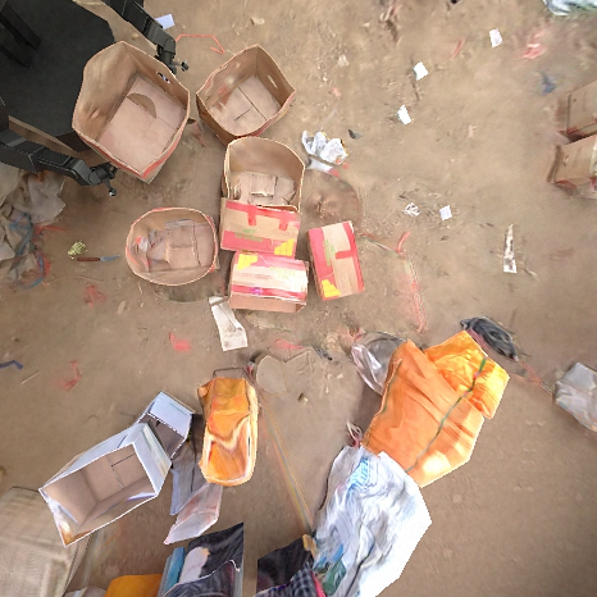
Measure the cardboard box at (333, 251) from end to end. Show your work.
Actual size ≈ 40.7 cm
Endpoints: (328, 225), (342, 297)
Size in the image = √((342 − 328)² + (297 − 225)²) = 73 px
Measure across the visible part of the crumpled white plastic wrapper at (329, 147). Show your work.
Actual size ≈ 31.9 cm
Endpoints: (301, 136), (348, 156)
Size in the image = √((348 − 301)² + (156 − 136)²) = 51 px
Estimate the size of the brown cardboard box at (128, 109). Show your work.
Actual size ≈ 47.7 cm
Endpoints: (101, 155), (158, 60)
Size in the image = √((158 − 101)² + (155 − 60)²) = 111 px
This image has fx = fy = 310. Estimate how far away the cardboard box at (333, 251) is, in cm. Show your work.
Distance = focal length × actual size ÷ size in the image = 310 × 40.7 ÷ 73 = 172.8 cm
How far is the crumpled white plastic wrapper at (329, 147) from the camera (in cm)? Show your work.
Distance = focal length × actual size ÷ size in the image = 310 × 31.9 ÷ 51 = 193.9 cm
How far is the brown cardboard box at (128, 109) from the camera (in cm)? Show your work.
Distance = focal length × actual size ÷ size in the image = 310 × 47.7 ÷ 111 = 133.2 cm
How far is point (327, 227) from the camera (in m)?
1.680
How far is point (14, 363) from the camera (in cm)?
169.4
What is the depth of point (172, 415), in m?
1.667
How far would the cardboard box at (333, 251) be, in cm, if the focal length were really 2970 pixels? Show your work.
Distance = focal length × actual size ÷ size in the image = 2970 × 40.7 ÷ 73 = 1655.9 cm
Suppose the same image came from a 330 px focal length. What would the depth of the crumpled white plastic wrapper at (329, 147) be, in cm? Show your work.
Distance = focal length × actual size ÷ size in the image = 330 × 31.9 ÷ 51 = 206.4 cm
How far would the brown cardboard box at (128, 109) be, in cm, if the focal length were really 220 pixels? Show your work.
Distance = focal length × actual size ÷ size in the image = 220 × 47.7 ÷ 111 = 94.5 cm
